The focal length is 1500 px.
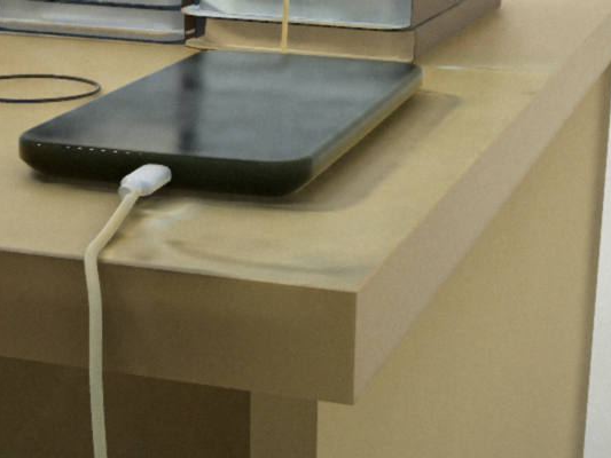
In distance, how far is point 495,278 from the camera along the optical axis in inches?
24.15

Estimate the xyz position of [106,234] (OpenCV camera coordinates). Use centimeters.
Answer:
(-4.3, 0.1, 32.6)

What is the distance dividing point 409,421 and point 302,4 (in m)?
0.162

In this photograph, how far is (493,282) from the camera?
1.998 ft

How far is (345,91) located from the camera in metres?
0.443

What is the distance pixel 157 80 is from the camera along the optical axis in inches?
17.86

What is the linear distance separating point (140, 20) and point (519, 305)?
0.226 metres

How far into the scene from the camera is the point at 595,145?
35.67 inches

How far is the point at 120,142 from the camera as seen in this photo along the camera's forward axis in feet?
1.232

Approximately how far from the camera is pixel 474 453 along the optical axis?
0.608 meters

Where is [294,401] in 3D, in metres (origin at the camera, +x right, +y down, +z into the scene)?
(-0.003, 0.044, 0.380)

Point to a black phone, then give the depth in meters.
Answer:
(295, 136), 0.385 meters

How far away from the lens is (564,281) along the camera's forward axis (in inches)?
32.76

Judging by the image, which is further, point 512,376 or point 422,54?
point 512,376

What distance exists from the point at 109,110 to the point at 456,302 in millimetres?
177

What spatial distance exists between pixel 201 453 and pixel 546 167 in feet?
1.501

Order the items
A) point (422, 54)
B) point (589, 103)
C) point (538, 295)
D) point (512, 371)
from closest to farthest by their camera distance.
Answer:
point (422, 54), point (512, 371), point (538, 295), point (589, 103)

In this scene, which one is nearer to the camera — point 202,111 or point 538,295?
point 202,111
